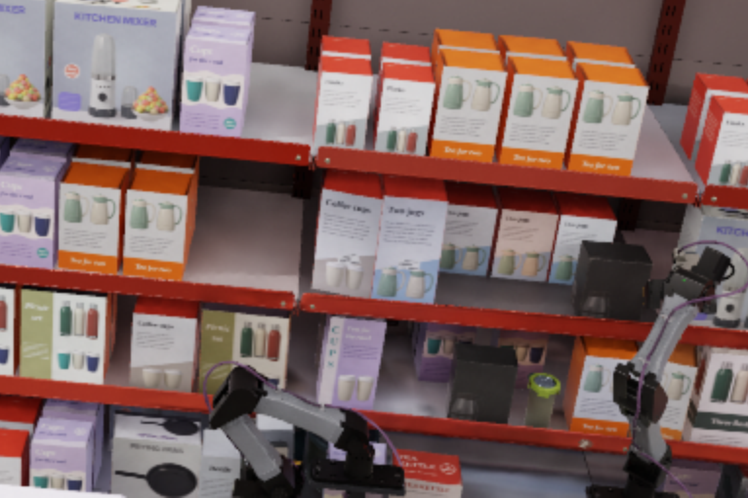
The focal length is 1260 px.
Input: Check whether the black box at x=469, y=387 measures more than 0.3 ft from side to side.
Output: Yes
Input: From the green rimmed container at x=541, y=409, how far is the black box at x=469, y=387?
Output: 0.6 ft
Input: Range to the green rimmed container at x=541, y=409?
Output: 9.8 ft
